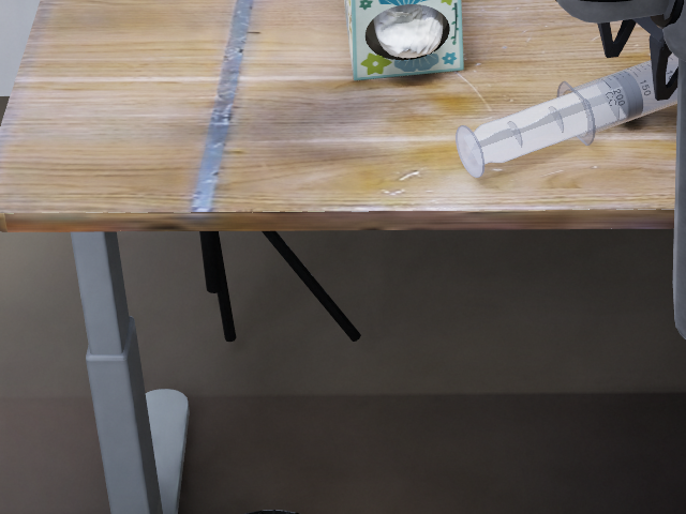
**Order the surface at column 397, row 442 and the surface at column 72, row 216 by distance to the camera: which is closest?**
surface at column 72, row 216

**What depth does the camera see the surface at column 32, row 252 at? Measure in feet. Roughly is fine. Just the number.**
12

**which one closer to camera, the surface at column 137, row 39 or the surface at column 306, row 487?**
surface at column 137, row 39

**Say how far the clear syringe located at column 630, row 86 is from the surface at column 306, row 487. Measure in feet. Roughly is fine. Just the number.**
4

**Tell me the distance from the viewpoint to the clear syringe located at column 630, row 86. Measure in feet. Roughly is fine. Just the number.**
8

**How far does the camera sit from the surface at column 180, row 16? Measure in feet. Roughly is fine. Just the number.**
9

